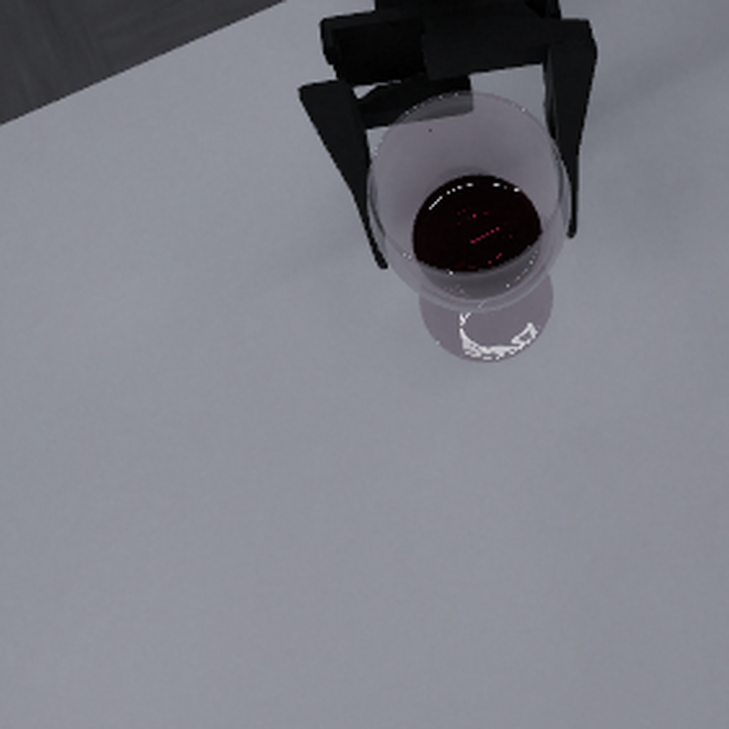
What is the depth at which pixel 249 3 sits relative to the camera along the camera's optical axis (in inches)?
60.91

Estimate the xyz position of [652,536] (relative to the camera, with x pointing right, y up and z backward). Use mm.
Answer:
(165, -97, -590)

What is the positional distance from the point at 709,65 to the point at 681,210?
0.104 meters

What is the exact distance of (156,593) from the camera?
2.051 ft

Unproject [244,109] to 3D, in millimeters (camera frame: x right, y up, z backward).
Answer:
(-77, 166, -670)

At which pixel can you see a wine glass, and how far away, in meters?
[471, 275], 0.371 meters

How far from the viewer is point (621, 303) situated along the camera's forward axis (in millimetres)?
614

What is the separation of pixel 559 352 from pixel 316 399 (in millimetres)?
146

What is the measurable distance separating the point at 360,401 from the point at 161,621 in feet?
0.516

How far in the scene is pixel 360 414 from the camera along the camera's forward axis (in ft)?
2.052

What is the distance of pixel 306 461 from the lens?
2.052 feet

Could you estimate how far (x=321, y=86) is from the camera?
0.413 metres

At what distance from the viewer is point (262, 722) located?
605 mm

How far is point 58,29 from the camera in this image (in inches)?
62.22
